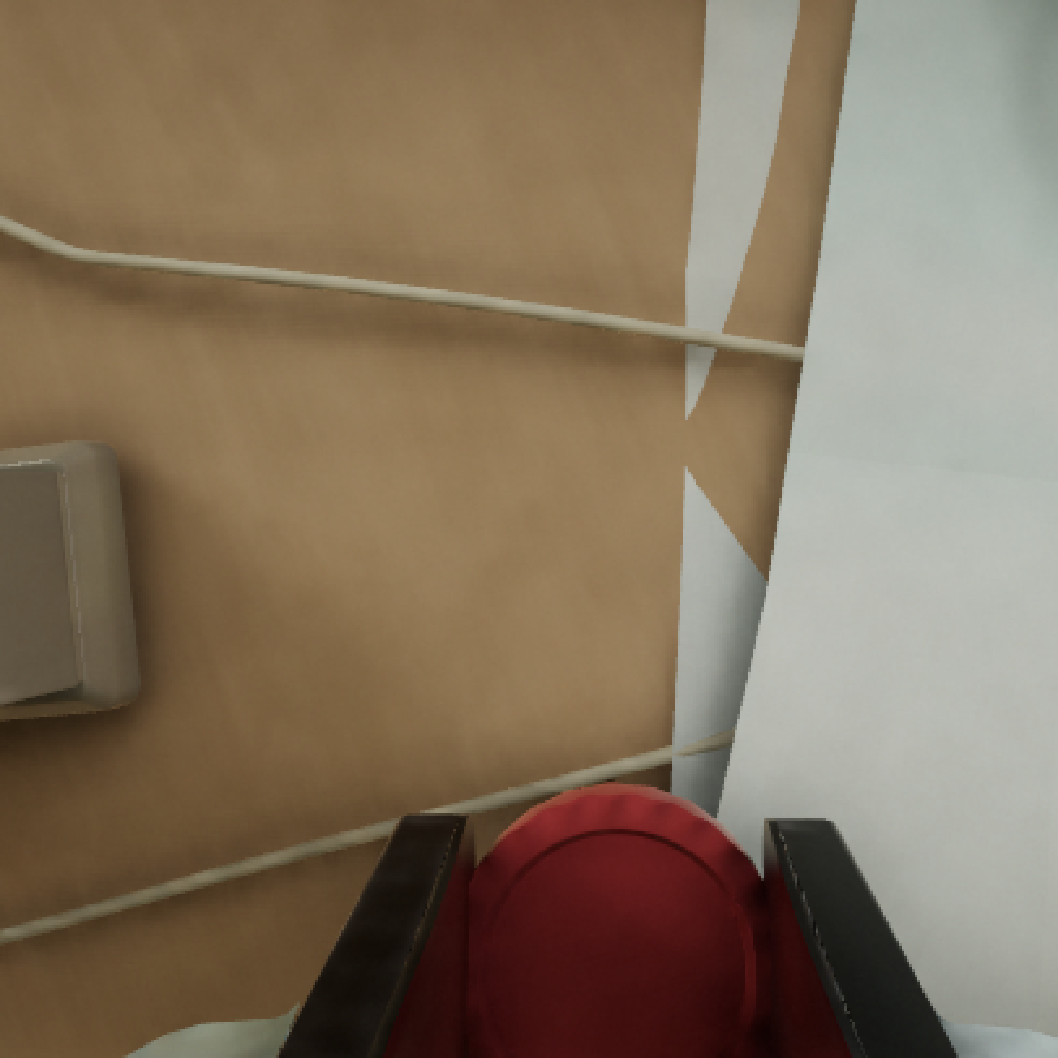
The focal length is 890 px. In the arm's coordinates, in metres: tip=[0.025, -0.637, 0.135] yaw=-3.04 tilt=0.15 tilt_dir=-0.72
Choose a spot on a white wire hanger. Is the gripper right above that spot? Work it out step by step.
White wire hanger: pixel (785, 350)
Going straight down, the gripper lands at: (644, 782)
Offset right in the image ≈ 0.019 m
Offset up in the image ≈ 0.059 m
Image right, in the arm's axes = (cos(yaw), sin(yaw)) = (cos(-3.04), sin(-3.04)) = (-0.995, -0.101)
Image up, in the arm's axes = (-sin(yaw), cos(yaw)) = (0.101, -0.995)
Move = offset right × image right + offset up × image up = 0.019 × (-0.995, -0.101) + 0.059 × (0.101, -0.995) = (-0.013, -0.061) m
Target = tip + move = (0.025, -0.637) + (-0.013, -0.061) = (0.012, -0.698) m
Distance to move = √((-0.013)² + (-0.061)²) = 0.062 m
Lined up (within 0.02 m)? 0.062 ≥ 0.02, so no
